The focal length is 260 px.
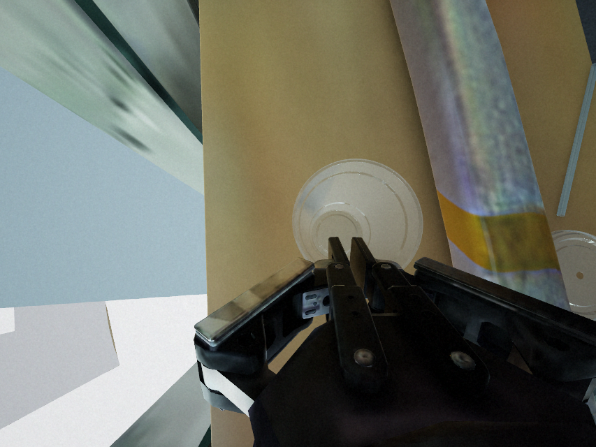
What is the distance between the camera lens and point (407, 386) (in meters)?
0.068

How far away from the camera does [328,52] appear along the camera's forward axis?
31.9 centimetres

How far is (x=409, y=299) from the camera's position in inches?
3.67

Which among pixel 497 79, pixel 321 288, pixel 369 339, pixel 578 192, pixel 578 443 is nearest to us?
pixel 578 443

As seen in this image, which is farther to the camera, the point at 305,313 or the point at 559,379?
the point at 305,313

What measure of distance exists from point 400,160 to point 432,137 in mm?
43

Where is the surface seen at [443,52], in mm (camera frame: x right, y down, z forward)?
(132, -157, 242)

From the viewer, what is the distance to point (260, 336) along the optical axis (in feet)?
0.267

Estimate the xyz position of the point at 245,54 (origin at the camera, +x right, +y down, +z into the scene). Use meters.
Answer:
(-0.068, -0.213, 0.321)

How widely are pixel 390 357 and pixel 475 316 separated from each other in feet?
0.160

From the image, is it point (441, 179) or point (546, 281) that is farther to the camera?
point (441, 179)

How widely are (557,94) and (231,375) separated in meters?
0.438

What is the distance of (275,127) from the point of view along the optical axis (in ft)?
1.006

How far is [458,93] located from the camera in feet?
0.767

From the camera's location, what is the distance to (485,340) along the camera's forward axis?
0.106 meters

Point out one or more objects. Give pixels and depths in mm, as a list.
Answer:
- drinking straw [577,137]: 294 mm

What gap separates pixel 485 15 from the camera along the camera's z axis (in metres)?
0.247

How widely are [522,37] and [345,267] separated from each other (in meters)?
0.397
